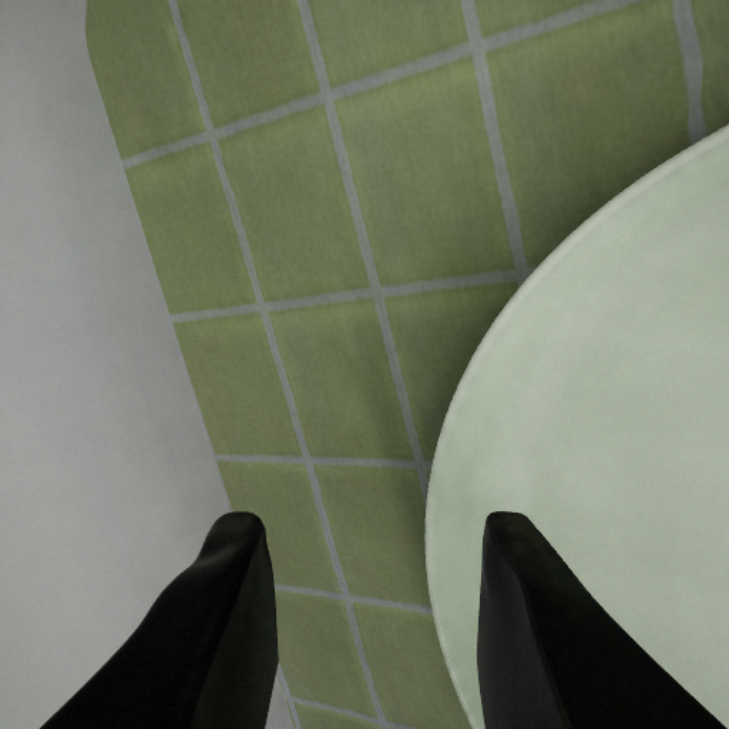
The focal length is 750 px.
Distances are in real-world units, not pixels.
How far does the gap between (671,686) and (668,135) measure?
11.0 cm

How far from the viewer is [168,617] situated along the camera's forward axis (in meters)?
0.069

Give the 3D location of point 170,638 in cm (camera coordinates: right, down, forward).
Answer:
(-1.7, 2.4, 6.6)

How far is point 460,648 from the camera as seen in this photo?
0.157 meters

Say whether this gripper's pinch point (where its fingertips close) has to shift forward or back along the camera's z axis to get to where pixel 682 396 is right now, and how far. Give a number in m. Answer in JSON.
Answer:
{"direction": "forward", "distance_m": 0.036}

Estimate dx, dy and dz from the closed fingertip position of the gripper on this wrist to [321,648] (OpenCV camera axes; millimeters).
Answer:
(-14, 70, 157)

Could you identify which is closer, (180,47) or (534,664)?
(534,664)

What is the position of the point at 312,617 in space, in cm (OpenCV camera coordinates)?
(-1.7, 8.3, 24.9)

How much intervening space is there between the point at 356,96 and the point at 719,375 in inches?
3.91

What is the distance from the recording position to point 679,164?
100mm

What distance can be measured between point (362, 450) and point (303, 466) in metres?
0.024

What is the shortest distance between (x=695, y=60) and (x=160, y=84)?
0.136m

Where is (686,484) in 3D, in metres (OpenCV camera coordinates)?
(0.058, 0.022, 0.135)

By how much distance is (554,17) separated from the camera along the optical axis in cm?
14.3

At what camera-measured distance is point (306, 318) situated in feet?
0.671

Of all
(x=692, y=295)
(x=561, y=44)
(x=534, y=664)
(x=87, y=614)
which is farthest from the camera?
(x=87, y=614)

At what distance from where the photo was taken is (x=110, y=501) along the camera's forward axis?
0.925ft

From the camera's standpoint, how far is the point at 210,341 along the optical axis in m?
0.229

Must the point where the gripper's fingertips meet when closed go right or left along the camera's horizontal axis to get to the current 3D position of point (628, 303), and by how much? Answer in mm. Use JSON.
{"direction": "right", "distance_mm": 46}

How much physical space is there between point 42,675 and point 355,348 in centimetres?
16.5

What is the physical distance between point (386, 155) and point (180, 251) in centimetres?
7.8

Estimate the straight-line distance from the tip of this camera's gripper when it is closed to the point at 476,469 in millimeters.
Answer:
59

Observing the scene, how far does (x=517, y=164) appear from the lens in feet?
0.516

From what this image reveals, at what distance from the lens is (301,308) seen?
0.204 metres

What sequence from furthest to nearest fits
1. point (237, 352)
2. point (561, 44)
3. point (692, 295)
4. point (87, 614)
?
1. point (87, 614)
2. point (237, 352)
3. point (561, 44)
4. point (692, 295)

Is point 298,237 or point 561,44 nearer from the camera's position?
point 561,44

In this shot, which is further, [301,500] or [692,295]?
[301,500]
